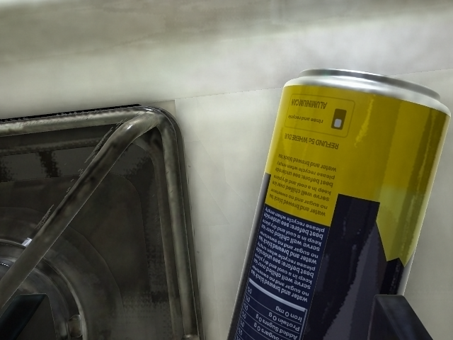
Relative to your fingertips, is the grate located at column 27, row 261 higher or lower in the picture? higher
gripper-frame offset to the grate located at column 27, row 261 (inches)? 2.8 in to the left, 0.5 in down, 1.6 in forward
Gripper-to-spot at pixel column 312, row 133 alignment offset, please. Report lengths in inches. 1.2 in to the right, 1.6 in up
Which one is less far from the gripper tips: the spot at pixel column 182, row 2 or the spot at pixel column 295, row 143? the spot at pixel column 295, row 143
